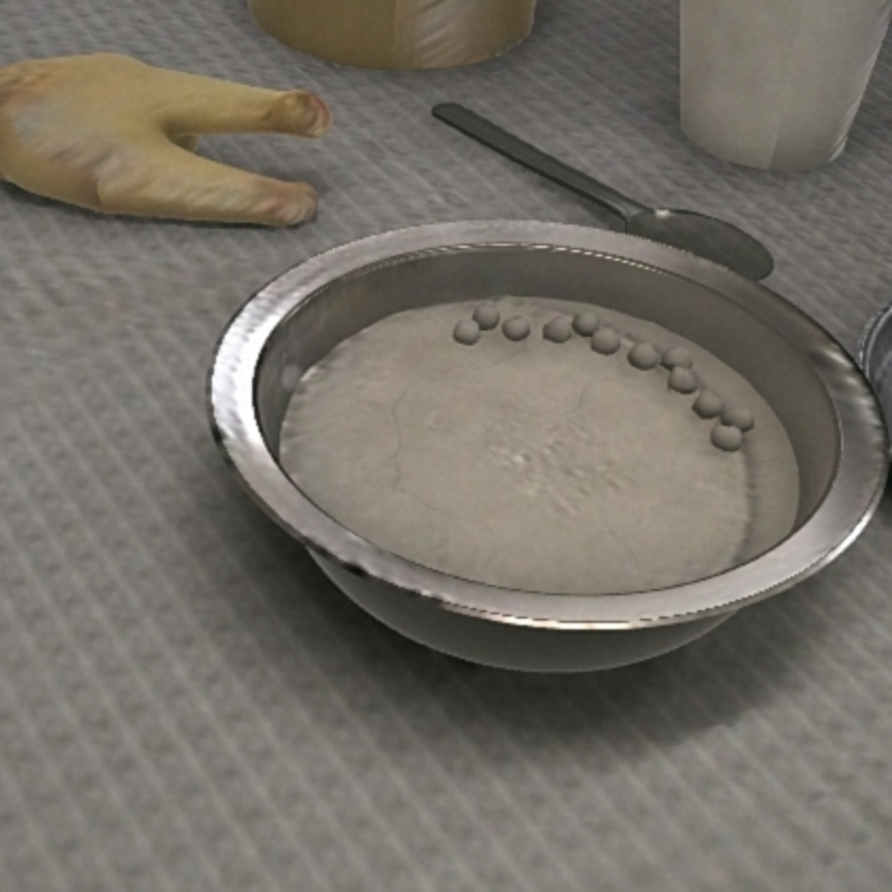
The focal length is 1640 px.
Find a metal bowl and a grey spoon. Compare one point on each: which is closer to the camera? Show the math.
Metal bowl: pixel (344, 293), depth ≈ 36.7 cm
Grey spoon: pixel (693, 225), depth ≈ 45.8 cm
Depths: 36.7 < 45.8
Closer to the camera: metal bowl
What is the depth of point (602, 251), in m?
0.382
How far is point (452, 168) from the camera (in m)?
0.485
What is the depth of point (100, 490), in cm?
36.0
